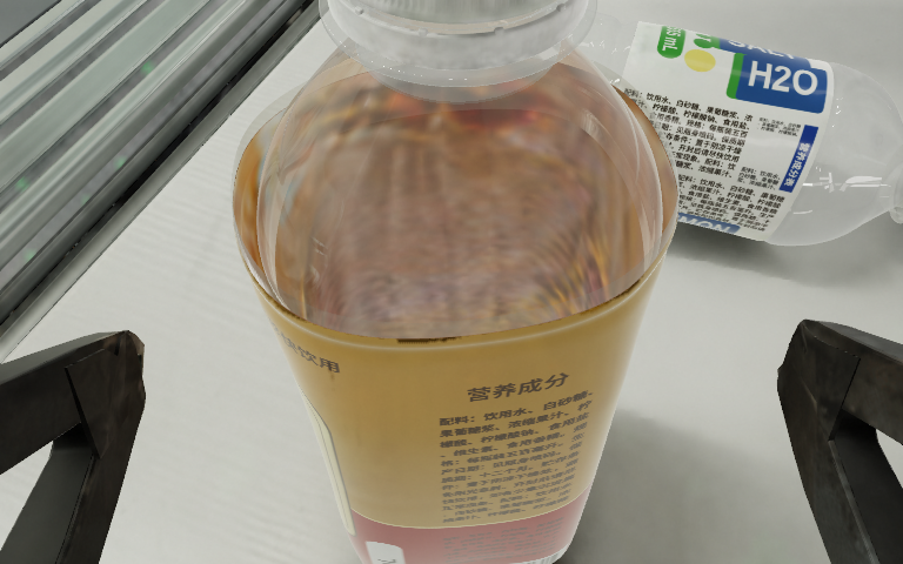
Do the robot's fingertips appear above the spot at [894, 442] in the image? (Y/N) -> Y.
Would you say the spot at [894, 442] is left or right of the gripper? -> right
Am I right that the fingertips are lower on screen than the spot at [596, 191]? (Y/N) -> Y.
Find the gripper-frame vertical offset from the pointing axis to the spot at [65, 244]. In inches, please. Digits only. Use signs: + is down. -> 2.6
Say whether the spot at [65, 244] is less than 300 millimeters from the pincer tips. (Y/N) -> Y.
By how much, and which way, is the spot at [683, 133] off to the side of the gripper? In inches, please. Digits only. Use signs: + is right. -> 3.0
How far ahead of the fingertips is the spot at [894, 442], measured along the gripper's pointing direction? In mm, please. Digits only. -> 81
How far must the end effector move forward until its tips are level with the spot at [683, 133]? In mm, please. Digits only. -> 136
